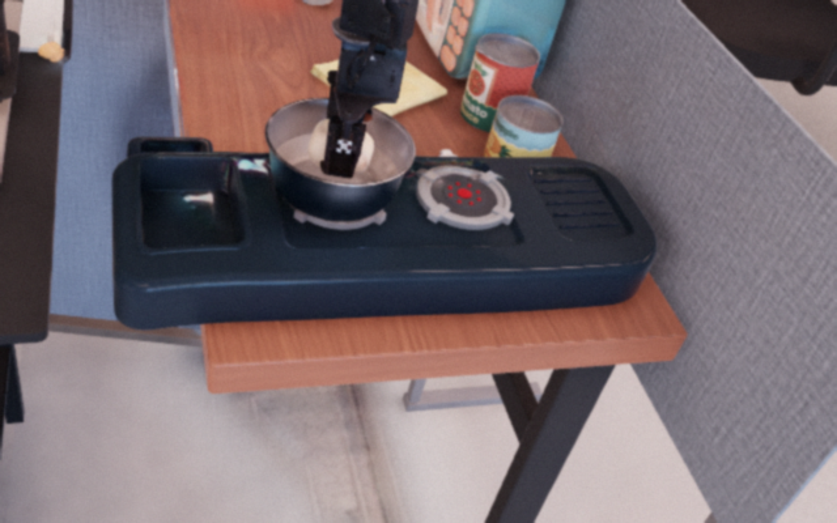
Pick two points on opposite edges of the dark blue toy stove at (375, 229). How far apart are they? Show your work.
Physical size: about 44.5 cm
Edge pixels: (112, 233), (651, 226)
Size in pixels = sqrt((651 - 112)^2 + (233 - 226)^2) = 539 px
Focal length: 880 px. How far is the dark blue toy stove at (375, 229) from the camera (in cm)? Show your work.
Depth = focal length * physical size / size in pixels = 880 * 44.5 / 539 = 72.7 cm
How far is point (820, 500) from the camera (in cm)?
158.5
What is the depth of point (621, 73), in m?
0.849
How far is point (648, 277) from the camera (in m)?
0.792
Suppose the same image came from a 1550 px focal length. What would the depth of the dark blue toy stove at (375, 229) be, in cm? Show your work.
Depth = focal length * physical size / size in pixels = 1550 * 44.5 / 539 = 128.0 cm
